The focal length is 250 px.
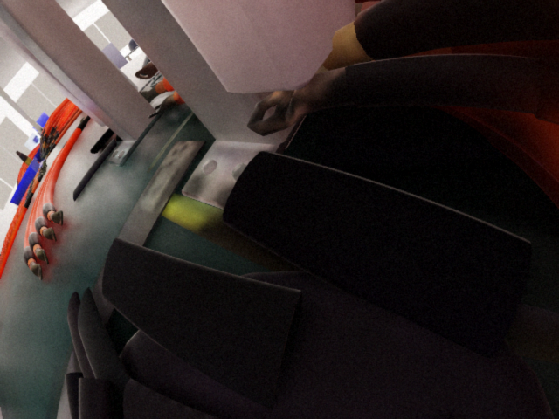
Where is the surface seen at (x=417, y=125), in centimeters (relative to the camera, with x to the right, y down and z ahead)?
(4.5, -2.7, 6.7)

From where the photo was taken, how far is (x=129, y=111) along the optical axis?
0.531ft

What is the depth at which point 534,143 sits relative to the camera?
31mm

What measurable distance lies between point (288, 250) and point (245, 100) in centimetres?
5.3

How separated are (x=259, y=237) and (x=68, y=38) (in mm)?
199

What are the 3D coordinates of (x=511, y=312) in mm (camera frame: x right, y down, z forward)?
(45, 20, 29)

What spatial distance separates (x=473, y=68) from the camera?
27mm

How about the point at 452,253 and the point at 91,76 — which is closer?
the point at 452,253

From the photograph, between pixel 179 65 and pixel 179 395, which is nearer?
pixel 179 395

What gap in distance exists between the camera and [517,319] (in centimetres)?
3.6

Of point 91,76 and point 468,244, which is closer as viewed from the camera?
point 468,244

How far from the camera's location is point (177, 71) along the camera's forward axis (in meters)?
0.077

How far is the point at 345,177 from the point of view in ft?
0.197

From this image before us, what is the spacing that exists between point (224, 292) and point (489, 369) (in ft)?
0.202

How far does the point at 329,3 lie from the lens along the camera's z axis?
0.145ft

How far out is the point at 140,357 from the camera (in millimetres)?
60

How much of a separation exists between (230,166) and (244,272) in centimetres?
4.7
